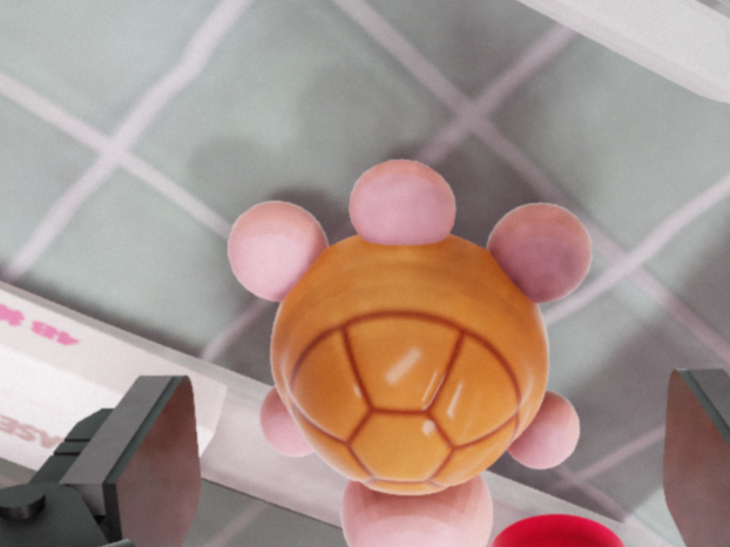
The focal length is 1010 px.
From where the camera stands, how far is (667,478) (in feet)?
0.484

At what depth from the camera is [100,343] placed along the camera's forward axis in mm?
186

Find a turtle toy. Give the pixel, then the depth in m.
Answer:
(358,348), 0.150 m

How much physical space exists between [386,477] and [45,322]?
0.070m

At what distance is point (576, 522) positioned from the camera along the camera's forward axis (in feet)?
0.675

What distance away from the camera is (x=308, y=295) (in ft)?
0.517

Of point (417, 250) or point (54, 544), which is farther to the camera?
point (417, 250)

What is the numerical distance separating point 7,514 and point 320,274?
0.065 metres

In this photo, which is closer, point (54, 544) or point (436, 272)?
point (54, 544)

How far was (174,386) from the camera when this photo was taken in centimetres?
14.2

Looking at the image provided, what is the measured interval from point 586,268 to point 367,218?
0.035 meters

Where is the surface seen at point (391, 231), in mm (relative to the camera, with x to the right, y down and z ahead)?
(4, -6, 151)

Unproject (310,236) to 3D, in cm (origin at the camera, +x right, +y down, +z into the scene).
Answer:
(-0.8, -0.6, 15.9)

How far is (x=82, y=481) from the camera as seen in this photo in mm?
115

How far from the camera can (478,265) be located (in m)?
0.154

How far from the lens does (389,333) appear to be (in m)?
0.149

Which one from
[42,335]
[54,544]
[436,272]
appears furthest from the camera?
[42,335]

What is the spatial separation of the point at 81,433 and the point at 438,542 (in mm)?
70
